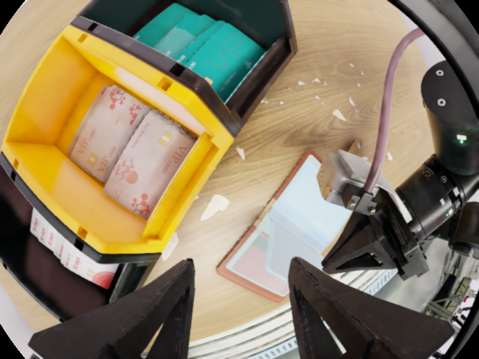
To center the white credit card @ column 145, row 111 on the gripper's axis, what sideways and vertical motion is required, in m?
left: 0.088 metres, then up: 0.083 metres
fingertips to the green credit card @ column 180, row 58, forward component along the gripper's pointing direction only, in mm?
about 113 millimetres
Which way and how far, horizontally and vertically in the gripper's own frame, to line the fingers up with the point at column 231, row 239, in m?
left: 0.008 metres, then down: 0.051 metres
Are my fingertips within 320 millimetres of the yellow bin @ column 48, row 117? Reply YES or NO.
YES
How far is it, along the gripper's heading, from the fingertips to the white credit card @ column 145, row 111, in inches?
about 3.9 inches
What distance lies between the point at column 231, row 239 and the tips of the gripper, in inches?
about 4.3 inches
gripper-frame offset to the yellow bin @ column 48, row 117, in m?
left: 0.187 metres, then up: 0.094 metres, then forward: 0.059 metres
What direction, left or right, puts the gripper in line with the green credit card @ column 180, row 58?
left
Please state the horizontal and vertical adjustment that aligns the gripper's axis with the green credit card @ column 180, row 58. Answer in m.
left: 0.056 metres, then up: 0.134 metres
